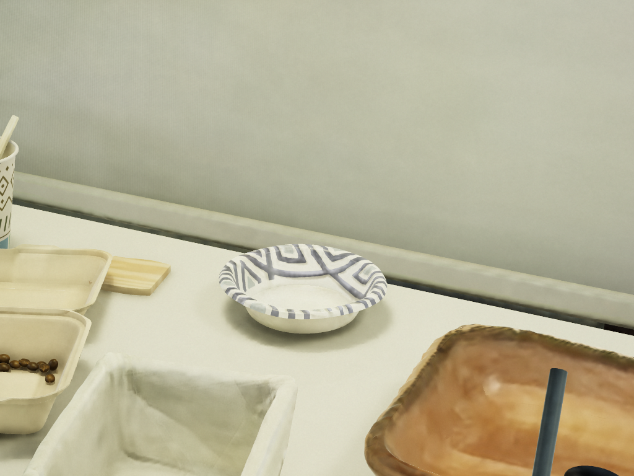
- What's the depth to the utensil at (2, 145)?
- 1.31 m
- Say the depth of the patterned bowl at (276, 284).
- 1.29 m
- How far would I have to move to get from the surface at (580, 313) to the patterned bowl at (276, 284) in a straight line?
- 0.30 m
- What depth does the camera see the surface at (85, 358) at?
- 1.16 m
